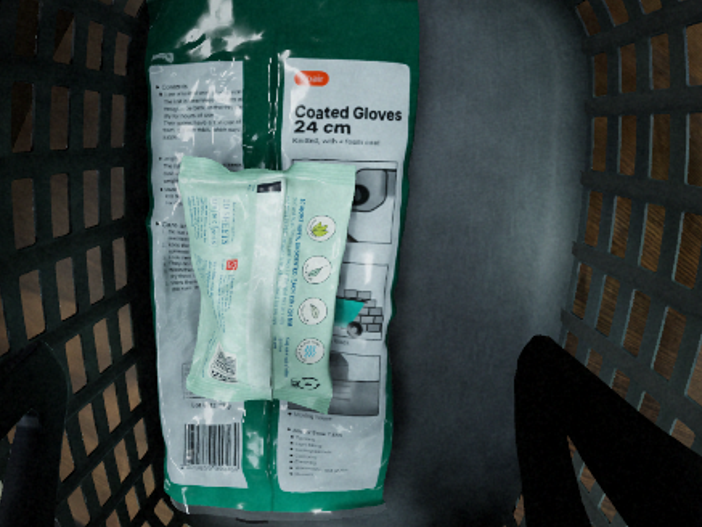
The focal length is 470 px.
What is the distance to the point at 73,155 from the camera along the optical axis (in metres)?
0.17

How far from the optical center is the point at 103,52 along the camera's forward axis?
17.4 cm

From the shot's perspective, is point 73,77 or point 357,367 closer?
point 73,77

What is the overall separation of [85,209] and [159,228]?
91 mm

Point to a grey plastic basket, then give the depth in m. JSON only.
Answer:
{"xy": [471, 169], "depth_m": 0.229}

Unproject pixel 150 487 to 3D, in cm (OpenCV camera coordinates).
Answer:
(-15.5, 18.1, 31.7)

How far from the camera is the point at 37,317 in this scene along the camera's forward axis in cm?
28.3

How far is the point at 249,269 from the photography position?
0.675ft

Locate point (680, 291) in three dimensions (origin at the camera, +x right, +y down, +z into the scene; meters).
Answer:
(0.122, 0.012, 0.144)

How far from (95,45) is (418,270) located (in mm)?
237

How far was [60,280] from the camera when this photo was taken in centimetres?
27.5

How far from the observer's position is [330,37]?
0.20 meters

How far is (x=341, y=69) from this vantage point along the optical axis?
19.9 centimetres

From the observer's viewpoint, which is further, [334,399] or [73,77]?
[334,399]

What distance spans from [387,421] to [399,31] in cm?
20.2

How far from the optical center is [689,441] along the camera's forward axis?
30.3 centimetres

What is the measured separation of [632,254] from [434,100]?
119mm
